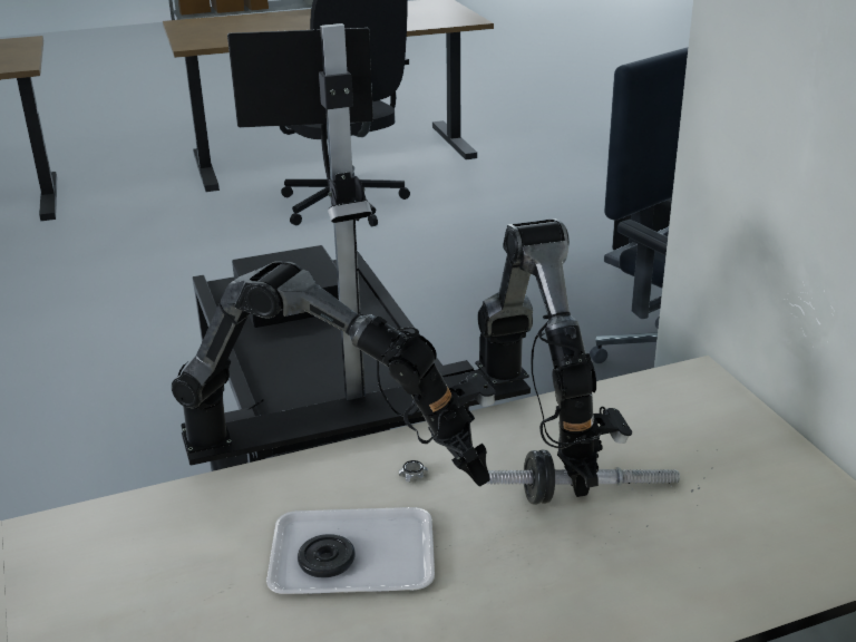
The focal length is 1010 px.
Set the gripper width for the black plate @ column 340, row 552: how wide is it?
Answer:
0.3ft
